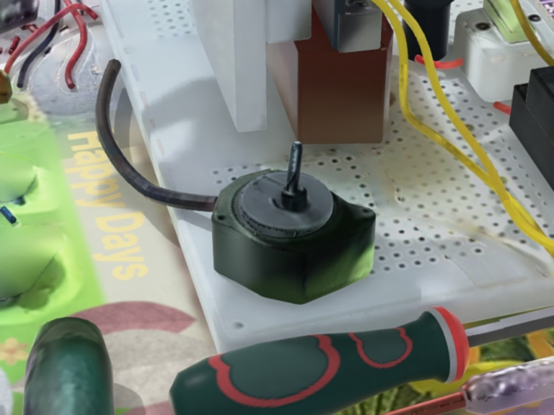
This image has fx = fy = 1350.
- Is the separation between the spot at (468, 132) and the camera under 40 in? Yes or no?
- yes
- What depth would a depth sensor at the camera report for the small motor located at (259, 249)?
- 18.2 in
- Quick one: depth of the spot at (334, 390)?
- 17.3 in
